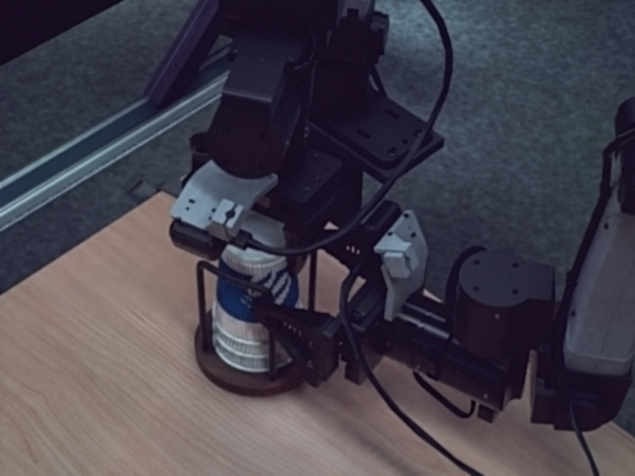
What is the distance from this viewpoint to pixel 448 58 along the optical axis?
1320 millimetres

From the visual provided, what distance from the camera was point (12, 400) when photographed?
146.7 centimetres

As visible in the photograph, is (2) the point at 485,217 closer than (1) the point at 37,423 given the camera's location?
No

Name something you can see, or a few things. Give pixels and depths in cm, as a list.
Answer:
- brown round cup holder (284, 374): 147.4 cm

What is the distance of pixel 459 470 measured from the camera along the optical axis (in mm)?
1425

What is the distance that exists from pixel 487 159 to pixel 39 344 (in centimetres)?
118.2

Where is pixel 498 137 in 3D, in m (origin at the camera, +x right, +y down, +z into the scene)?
(0.265, -0.147, 2.605)

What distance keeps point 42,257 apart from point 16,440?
3.228 feet

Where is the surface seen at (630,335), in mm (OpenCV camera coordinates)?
(228, 71, 1297)

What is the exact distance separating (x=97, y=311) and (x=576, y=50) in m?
1.395

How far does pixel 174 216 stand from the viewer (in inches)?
52.13

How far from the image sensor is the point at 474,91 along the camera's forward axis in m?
2.676

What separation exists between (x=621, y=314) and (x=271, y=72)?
30.6cm

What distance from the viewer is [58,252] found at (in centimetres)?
241.1

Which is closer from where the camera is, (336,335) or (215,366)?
(336,335)

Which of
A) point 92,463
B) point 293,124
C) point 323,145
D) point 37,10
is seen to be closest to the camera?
point 293,124

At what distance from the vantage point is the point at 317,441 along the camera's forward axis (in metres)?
1.443

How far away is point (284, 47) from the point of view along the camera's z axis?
126.9cm
